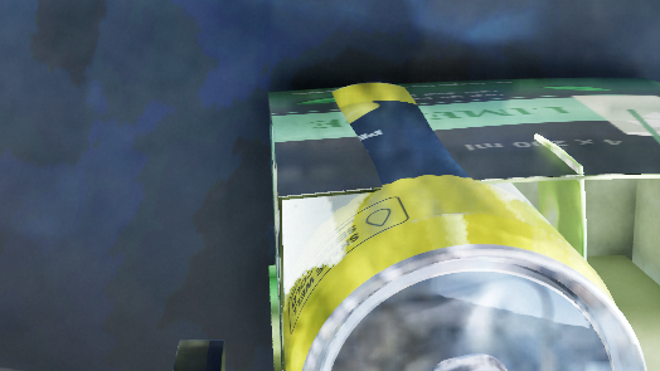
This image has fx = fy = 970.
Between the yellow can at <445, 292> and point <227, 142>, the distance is 150 millimeters.
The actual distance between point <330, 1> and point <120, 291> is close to 109 millimeters.
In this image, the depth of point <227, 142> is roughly 286 millimeters.
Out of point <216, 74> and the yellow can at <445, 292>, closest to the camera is the yellow can at <445, 292>.
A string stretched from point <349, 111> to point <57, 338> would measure 125 millimeters.
